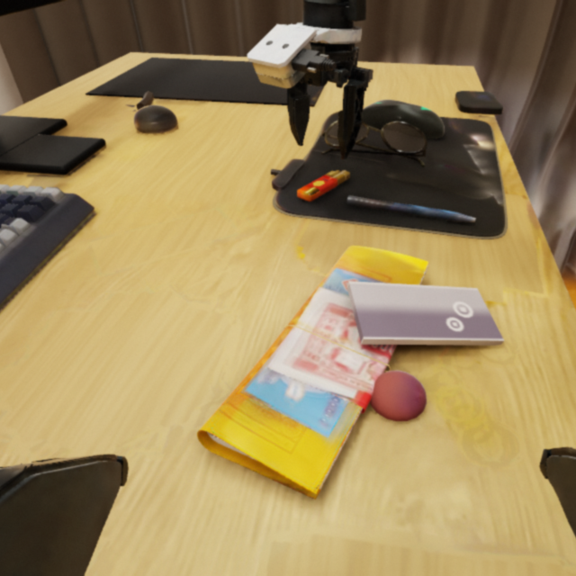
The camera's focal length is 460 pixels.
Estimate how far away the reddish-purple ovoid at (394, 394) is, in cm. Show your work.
Physical size: about 3.5 cm
Opposite edges: (373, 389), (426, 403)
Size in pixels = sqrt((426 - 373)^2 + (403 - 389)^2) = 55 px
Distance from the camera = focal length * physical size / size in pixels = 460 * 3.5 / 55 = 29.3 cm
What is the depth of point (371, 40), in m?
1.29
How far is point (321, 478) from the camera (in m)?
0.26
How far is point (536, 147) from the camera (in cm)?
135.9
